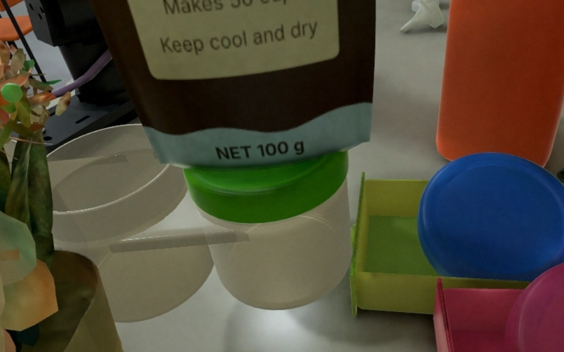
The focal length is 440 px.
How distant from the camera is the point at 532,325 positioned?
17.5 centimetres

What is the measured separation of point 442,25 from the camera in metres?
0.545

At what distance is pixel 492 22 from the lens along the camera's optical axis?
0.823 feet

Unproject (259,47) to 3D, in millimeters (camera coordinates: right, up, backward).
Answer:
(-8, 51, -173)

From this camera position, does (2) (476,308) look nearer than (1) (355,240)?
Yes

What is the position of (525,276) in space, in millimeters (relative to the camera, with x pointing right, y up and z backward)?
(122, -50, -213)

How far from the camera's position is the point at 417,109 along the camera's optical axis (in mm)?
392

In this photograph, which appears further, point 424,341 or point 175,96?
point 424,341

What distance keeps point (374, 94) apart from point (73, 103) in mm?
298

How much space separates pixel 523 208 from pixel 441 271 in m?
0.056

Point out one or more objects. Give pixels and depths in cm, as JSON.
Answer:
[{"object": "green lid", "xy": [249, 204], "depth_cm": 19.4}]

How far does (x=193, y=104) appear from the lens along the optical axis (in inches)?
7.46

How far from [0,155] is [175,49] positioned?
2.97 inches

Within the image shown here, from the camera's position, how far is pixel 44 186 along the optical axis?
0.547 feet

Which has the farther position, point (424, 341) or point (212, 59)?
point (424, 341)

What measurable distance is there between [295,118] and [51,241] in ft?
0.372

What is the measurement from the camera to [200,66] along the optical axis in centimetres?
17.8

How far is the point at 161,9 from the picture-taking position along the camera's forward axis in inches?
6.70
